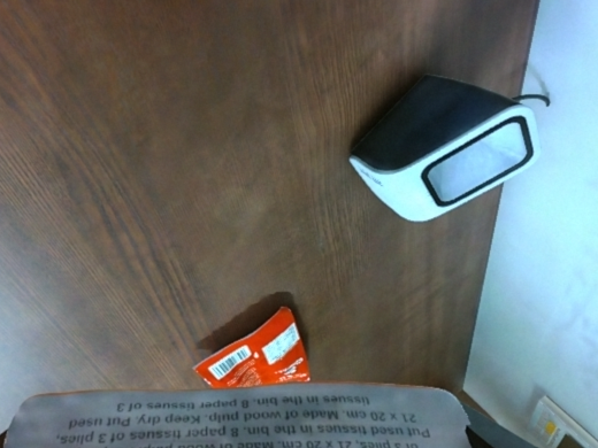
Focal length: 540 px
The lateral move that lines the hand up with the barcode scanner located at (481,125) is 188 mm right.
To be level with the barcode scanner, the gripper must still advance 317 mm.
